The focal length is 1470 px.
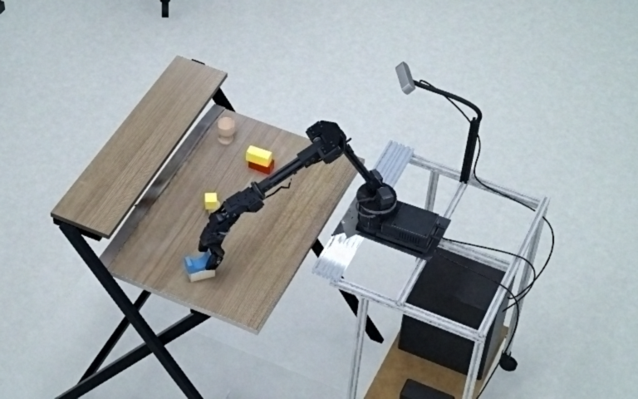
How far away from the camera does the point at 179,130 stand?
3683 millimetres

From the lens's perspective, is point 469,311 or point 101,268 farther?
point 469,311

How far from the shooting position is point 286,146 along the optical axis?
3851 mm

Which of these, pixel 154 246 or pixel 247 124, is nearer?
pixel 154 246

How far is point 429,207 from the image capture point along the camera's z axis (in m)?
3.976

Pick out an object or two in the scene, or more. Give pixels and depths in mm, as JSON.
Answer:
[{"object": "wooden egg cup", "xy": [223, 125], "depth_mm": 3838}, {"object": "yellow rectangular block", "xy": [256, 158], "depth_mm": 3744}, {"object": "blue arch", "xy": [194, 265], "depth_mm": 3495}]

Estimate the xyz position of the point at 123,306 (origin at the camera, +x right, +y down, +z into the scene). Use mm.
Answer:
(-474, 259, 3562)

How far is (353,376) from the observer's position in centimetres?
380.0

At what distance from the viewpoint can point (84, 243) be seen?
11.397ft

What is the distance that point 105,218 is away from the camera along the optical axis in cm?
346.6

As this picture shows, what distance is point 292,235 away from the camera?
11.940 ft

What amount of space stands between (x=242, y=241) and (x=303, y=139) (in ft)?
1.299

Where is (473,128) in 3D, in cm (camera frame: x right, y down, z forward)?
(38.4, -17.7, 365.9)

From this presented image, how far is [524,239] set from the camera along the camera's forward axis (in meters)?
3.672

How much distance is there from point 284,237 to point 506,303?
704 mm

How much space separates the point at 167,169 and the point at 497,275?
3.019 feet

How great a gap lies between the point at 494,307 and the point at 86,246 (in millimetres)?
983
